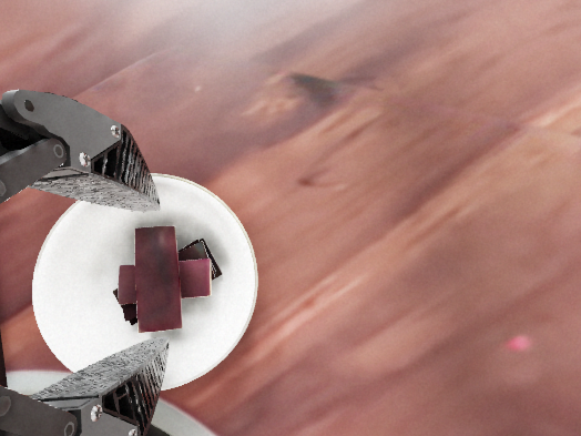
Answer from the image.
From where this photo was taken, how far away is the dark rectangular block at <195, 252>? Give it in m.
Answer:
Approx. 0.218 metres.
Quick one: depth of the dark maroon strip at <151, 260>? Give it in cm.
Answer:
Approx. 21.1 centimetres.
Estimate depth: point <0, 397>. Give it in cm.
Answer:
Approx. 8.5 centimetres.
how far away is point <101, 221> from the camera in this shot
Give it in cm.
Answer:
Approx. 20.5 centimetres.
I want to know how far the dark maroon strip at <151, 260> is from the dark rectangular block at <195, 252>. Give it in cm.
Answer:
Approx. 2.5 centimetres.
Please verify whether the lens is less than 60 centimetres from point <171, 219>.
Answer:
Yes.
